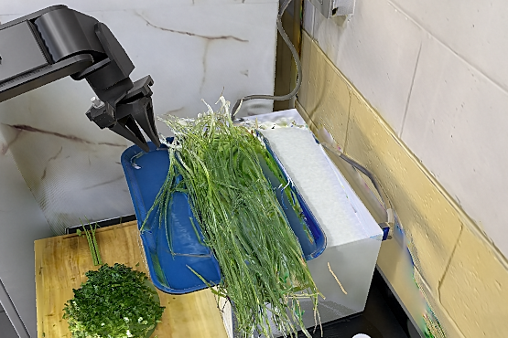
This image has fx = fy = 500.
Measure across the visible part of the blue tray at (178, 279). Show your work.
Real size ≈ 9.7 cm
Edge pixels: (146, 258), (197, 235)
Size in pixels = √((197 - 146)² + (258 - 235)²) = 56 px
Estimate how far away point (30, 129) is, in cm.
106.9
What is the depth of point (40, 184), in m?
1.17
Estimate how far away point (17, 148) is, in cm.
108.9
